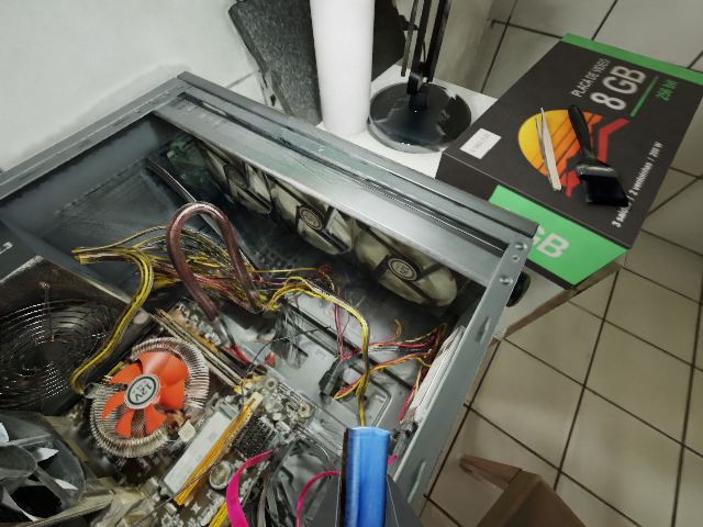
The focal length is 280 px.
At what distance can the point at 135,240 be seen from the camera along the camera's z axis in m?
0.38

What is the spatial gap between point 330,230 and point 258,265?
0.393ft

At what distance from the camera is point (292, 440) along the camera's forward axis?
0.944 ft

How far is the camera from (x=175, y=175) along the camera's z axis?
37.8 cm

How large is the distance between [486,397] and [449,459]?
0.800ft

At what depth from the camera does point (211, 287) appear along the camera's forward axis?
32.6 centimetres

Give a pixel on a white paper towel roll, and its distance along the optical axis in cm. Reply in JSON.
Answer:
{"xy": [353, 56], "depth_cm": 32.4}

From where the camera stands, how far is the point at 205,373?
0.934ft

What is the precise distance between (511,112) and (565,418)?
113.0 centimetres

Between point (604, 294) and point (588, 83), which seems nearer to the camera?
point (588, 83)

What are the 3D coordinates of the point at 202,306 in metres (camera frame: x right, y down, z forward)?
(-0.141, 0.041, 0.270)

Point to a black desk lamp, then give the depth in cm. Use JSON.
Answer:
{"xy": [391, 119], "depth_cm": 40.1}

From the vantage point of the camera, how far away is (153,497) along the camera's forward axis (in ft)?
0.88

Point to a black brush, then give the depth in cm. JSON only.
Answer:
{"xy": [597, 183], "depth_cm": 24.4}

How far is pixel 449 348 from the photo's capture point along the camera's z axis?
23.7 centimetres

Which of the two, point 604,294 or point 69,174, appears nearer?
point 69,174

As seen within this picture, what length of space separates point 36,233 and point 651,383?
65.63 inches

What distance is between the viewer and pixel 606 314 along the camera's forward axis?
1.17 m

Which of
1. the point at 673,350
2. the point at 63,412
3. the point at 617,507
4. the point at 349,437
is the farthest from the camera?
the point at 673,350

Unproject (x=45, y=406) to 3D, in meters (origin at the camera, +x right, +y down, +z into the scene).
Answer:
(-0.313, 0.147, 0.291)
